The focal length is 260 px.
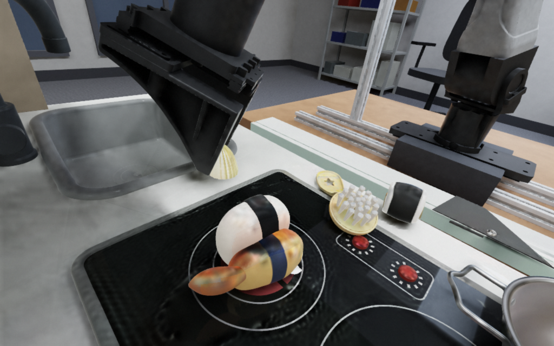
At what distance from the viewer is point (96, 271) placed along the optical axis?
15.4 cm

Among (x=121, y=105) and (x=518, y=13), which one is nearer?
(x=518, y=13)

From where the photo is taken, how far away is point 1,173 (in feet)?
0.750

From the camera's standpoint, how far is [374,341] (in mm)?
136

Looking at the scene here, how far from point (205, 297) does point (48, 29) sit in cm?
32.3

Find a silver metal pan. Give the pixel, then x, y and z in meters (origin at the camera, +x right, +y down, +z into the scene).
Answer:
(538, 312), at (0.151, 0.081, 0.148)

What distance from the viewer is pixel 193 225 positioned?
7.65 inches

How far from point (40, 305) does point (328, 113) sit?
1.879 ft

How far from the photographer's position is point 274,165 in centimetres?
29.1

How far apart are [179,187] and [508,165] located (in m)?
0.434

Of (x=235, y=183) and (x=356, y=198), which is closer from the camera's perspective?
(x=356, y=198)

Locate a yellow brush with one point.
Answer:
(360,210)

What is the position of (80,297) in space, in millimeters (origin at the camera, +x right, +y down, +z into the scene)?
(-108, 69, 141)

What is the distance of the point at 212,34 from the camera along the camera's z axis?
0.583 ft

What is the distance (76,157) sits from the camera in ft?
1.214

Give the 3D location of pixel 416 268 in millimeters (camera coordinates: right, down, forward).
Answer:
(99, 67, 181)

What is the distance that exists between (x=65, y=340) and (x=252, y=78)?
19.1cm

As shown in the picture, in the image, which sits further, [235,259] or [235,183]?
[235,183]

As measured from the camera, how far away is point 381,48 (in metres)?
0.489
